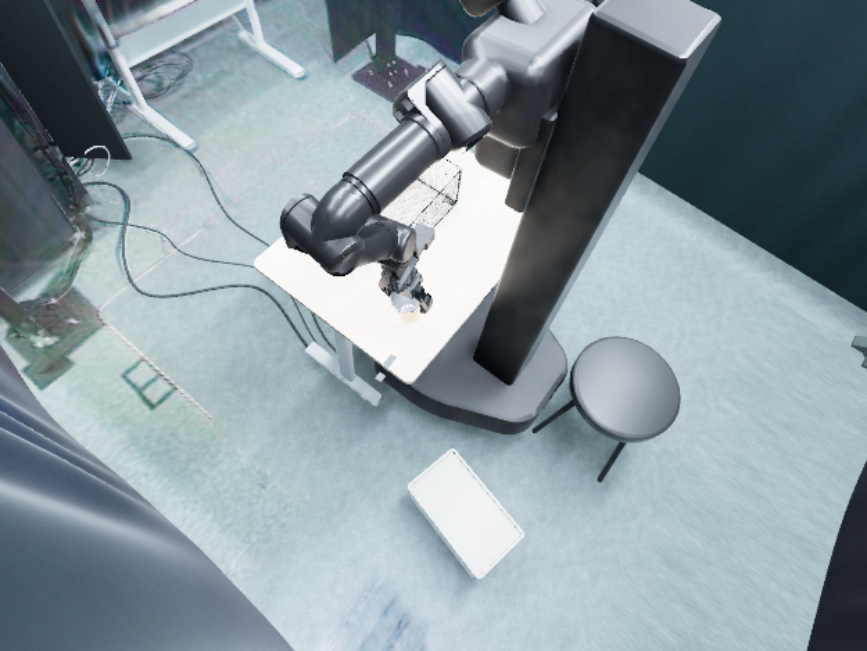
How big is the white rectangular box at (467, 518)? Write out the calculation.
Actual size ≈ 35.0 cm
Edges: (426, 469), (501, 559)
Size in the image = √((501 − 426)² + (559 − 469)²) = 117 px
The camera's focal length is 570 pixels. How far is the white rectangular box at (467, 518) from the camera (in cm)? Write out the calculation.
Depth = focal length × actual size ÷ size in the image = 570 × 35.0 ÷ 117 = 170.5 cm
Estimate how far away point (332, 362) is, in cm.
213.5
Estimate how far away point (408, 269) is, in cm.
128.7
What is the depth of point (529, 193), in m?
1.186
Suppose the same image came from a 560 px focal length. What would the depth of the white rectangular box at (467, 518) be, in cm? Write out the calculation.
Depth = focal length × actual size ÷ size in the image = 560 × 35.0 ÷ 117 = 167.5 cm
